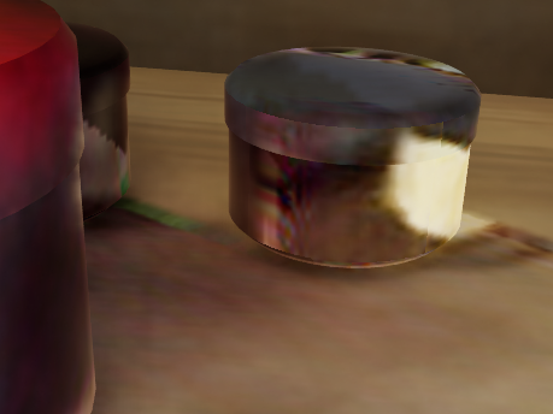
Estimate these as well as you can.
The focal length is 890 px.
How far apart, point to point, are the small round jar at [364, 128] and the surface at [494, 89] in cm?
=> The direct distance between the small round jar at [364, 128] and the surface at [494, 89] works out to 15.9 cm.
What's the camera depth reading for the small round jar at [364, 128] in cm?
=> From the lens, the small round jar at [364, 128] is about 18.2 cm away.
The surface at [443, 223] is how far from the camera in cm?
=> The distance between the lens and the surface at [443, 223] is 20.3 cm.
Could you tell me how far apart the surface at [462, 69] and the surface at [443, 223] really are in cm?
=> The actual distance between the surface at [462, 69] and the surface at [443, 223] is close to 13.7 cm.
